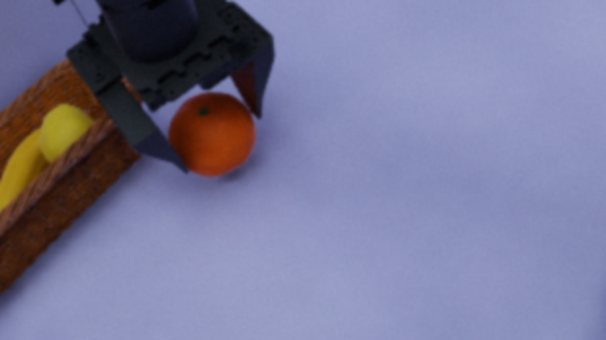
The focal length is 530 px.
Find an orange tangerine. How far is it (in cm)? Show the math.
Position in the image: (217, 120)
Edges: (189, 98), (238, 167)
Size in pixels = √((238 − 189)² + (167 − 98)²) = 85 px
Physical size ≈ 6.8 cm
Distance = focal length × physical size / size in pixels = 530 × 6.8 / 85 = 42.4 cm
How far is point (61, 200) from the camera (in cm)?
44.4
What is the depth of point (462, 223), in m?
0.314
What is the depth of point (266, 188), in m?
0.408
